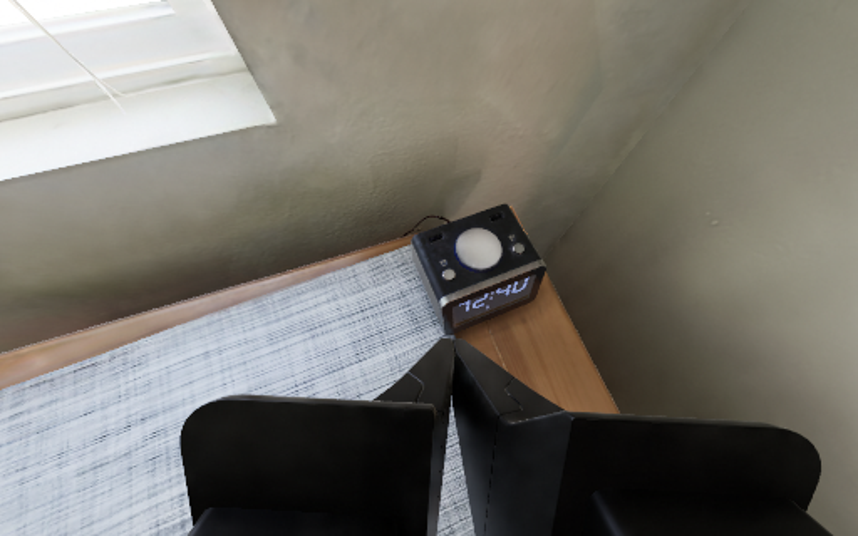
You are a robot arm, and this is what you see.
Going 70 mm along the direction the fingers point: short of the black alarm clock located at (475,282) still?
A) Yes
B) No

A) Yes

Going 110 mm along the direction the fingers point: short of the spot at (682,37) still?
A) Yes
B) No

A) Yes

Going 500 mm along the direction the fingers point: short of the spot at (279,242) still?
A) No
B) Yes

A) No

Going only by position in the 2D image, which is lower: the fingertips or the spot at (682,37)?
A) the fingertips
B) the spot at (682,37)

A) the fingertips

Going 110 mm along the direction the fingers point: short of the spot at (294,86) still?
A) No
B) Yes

B) Yes

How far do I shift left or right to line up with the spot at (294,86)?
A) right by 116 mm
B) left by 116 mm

B) left by 116 mm

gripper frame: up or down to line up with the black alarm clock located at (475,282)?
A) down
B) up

A) down

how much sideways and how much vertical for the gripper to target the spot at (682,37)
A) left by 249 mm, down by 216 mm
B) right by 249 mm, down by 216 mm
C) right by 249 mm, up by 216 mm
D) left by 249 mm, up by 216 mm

C) right by 249 mm, up by 216 mm

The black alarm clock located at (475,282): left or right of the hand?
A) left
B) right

B) right

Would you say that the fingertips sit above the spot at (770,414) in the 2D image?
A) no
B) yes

B) yes

